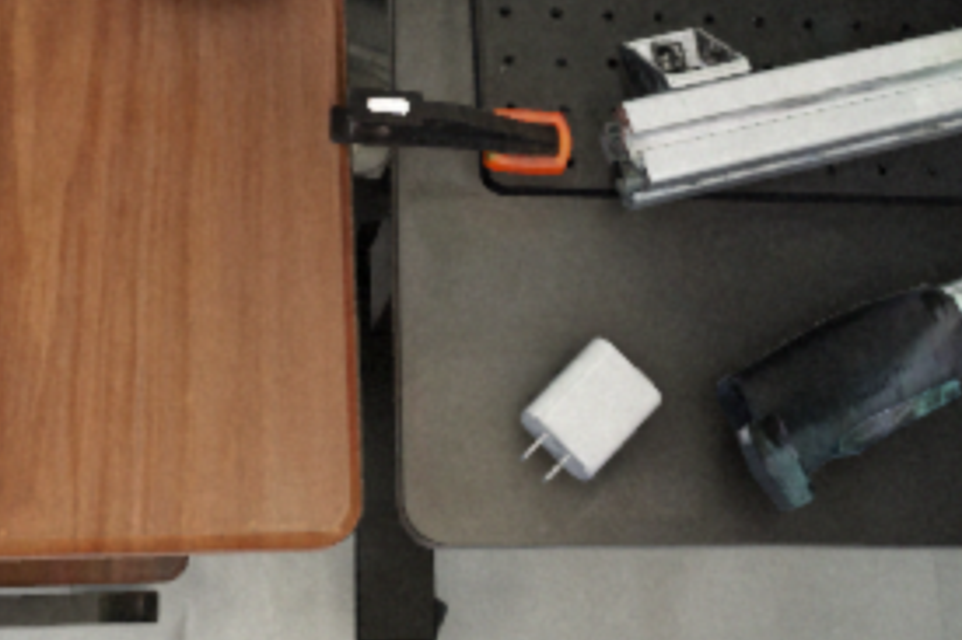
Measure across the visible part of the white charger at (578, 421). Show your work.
Real size ≈ 5.2 cm
Edge pixels: (549, 453), (632, 365)
Apparent size = √((632 - 549)² + (453 - 365)²) = 121 px
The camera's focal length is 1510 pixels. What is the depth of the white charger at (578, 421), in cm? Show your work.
Distance from the camera = focal length × real size / apparent size = 1510 × 5.2 / 121 = 64.9 cm
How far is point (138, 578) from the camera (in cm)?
124.9
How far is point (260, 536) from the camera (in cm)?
60.1
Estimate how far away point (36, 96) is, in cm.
65.8
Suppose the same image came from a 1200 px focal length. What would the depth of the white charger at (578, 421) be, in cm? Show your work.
Distance from the camera = focal length × real size / apparent size = 1200 × 5.2 / 121 = 51.6 cm
